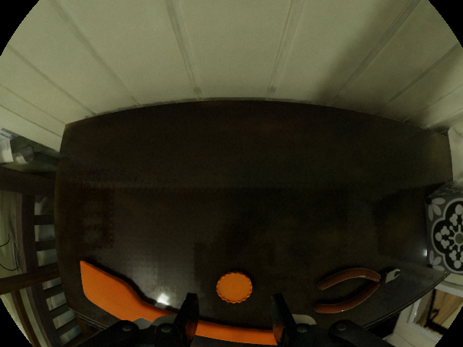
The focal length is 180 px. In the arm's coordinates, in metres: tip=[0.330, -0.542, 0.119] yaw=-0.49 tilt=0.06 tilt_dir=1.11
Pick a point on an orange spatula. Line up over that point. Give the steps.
Orange spatula: at (127, 301)
Where the gripper would land: (234, 282)
Error right in the picture ≈ -0.108 m
Error up in the picture ≈ -0.034 m
Picture right, in the arm's axes = (cos(yaw), sin(yaw)) = (cos(-0.49), sin(-0.49)) = (0.882, -0.471)
Picture up, in the arm's axes = (-sin(yaw), cos(yaw)) = (0.471, 0.882)
Move = error right · picture right + error up · picture up = -0.108 · (0.882, -0.471) + (-0.034) · (0.471, 0.882) = (-0.111, 0.021) m
New position = tip + move = (0.330, -0.542) + (-0.111, 0.021) = (0.219, -0.521) m
Distance to move = √((-0.111)² + 0.021²) = 0.113 m
Lined up before the move (within 0.02 m)? 0.113 ≥ 0.02, so no
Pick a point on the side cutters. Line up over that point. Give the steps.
Side cutters: at (346, 306)
Where the gripper would land: (234, 282)
Error right in the picture ≈ 0.118 m
Error up in the picture ≈ -0.043 m
Picture right, in the arm's axes = (cos(yaw), sin(yaw)) = (cos(-0.49), sin(-0.49)) = (0.882, -0.471)
Picture up, in the arm's axes = (-sin(yaw), cos(yaw)) = (0.471, 0.882)
Move = error right · picture right + error up · picture up = 0.118 · (0.882, -0.471) + (-0.043) · (0.471, 0.882) = (0.084, -0.094) m
New position = tip + move = (0.330, -0.542) + (0.084, -0.094) = (0.414, -0.636) m
Distance to move = √(0.084² + (-0.094)²) = 0.126 m
Lined up before the move (within 0.02 m)? 0.126 ≥ 0.02, so no
